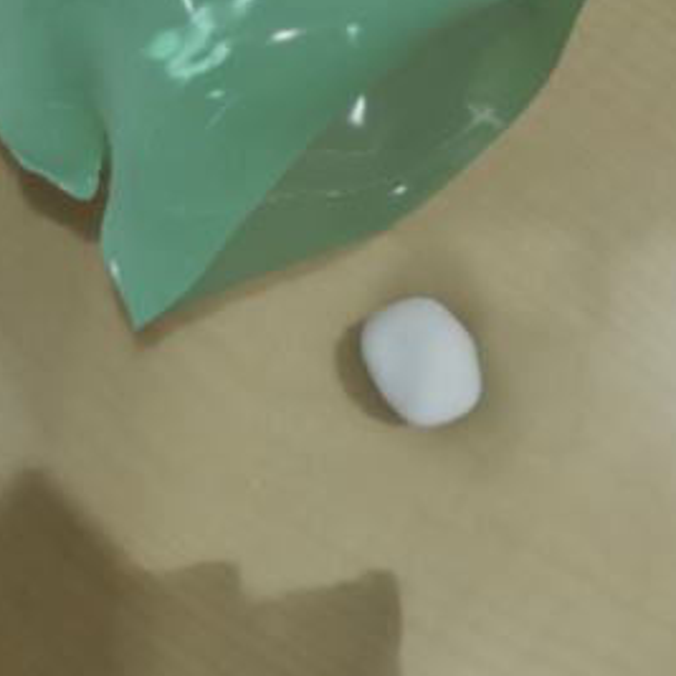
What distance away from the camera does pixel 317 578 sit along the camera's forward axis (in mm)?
160

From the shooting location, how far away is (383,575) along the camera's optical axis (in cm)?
15.6

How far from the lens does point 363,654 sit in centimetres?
15.5

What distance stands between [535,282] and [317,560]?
4.04 inches

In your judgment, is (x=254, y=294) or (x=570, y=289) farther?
(x=254, y=294)

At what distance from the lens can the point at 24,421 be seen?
7.56 inches

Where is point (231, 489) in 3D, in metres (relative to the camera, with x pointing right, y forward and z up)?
(-0.033, 0.169, -0.045)

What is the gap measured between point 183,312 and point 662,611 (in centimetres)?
17.2

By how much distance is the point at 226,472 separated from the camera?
0.170 metres

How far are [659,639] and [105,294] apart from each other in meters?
0.208

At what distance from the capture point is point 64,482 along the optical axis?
0.608ft

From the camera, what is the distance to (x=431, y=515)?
0.504 feet

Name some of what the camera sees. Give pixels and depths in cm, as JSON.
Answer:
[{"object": "crumpled mint-green sheet", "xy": [274, 110], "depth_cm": 8.9}, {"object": "marshmallow", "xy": [441, 373], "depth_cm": 13.0}]

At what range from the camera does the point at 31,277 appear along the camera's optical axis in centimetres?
19.6

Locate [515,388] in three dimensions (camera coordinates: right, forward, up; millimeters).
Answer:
(48, 150, -14)

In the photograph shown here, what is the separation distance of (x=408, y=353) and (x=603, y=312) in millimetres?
60
